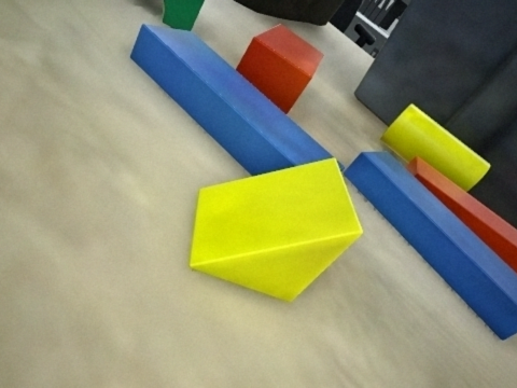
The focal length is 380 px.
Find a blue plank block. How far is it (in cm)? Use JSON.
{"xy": [422, 213], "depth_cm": 15.5}
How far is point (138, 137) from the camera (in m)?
0.116
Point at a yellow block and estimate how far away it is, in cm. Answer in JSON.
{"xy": [281, 243], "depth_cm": 8.5}
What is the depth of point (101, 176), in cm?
9.6
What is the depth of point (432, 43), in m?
0.260
